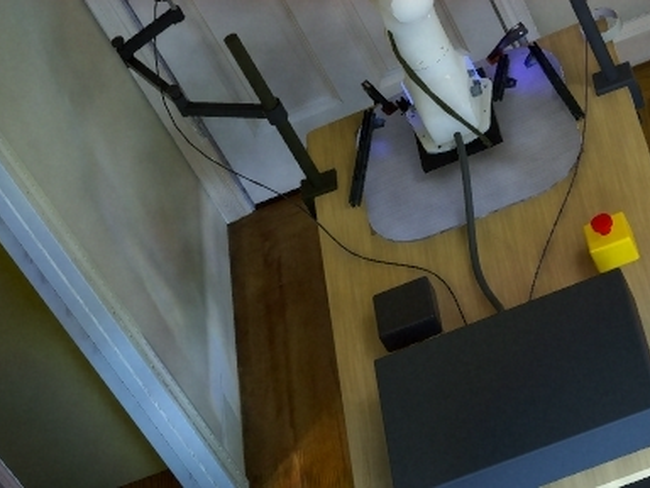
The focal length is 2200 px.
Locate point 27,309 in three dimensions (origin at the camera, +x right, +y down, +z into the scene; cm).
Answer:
(-66.4, 14.6, 493.6)

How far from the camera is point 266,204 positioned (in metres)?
5.855

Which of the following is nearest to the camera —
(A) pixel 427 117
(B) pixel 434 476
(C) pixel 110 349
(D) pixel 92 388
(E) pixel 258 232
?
(B) pixel 434 476

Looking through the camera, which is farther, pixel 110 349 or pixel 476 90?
pixel 110 349

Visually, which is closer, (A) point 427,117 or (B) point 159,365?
(A) point 427,117

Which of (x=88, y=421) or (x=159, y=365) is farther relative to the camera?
(x=88, y=421)

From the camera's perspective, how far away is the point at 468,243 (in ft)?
13.991

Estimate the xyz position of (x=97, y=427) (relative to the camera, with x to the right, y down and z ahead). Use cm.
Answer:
(-53.7, 43.3, 520.5)

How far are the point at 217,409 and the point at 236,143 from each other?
836 mm

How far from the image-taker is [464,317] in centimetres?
412.7

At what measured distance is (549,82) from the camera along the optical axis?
4.484 metres

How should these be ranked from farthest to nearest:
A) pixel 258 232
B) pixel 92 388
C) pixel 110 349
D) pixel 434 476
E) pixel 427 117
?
1. pixel 258 232
2. pixel 92 388
3. pixel 110 349
4. pixel 427 117
5. pixel 434 476

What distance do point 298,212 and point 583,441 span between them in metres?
2.174

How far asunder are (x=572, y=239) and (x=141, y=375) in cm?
113.1

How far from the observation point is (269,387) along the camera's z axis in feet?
17.607

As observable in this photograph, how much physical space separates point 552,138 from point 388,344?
0.571 meters

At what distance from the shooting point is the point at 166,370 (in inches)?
192.64

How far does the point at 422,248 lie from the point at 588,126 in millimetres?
411

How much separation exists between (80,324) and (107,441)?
63.2 cm

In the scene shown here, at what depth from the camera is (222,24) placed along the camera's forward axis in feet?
17.882

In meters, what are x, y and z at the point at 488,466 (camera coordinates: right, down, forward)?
(0.276, 0.376, 3.725)

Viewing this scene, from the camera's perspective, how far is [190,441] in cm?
496.3

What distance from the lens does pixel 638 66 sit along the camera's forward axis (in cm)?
560.9
